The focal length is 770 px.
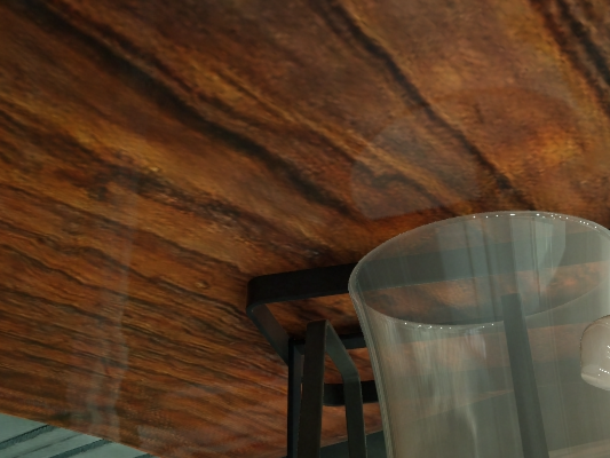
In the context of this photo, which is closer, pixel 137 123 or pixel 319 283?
pixel 137 123

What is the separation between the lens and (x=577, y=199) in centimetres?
25.9

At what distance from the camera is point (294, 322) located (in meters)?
0.336

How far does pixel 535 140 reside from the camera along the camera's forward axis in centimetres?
23.0

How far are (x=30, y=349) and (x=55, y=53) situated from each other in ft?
0.649

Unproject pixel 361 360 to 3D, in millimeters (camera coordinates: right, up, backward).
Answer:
(27, -64, -375)

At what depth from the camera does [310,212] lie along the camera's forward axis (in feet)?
0.858

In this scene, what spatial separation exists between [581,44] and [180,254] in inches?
6.15

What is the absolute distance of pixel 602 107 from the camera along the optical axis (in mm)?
218

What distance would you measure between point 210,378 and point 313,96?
21.8 centimetres

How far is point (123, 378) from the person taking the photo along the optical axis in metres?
0.389

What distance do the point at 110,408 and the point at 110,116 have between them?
25.2 centimetres

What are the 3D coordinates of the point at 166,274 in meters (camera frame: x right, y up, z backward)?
(-0.053, -0.017, -0.296)

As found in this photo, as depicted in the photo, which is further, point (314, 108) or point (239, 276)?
point (239, 276)

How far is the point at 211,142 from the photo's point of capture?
0.227m

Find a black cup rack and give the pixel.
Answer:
(302,281)

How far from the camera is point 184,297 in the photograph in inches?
12.34

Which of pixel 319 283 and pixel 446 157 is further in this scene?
pixel 319 283
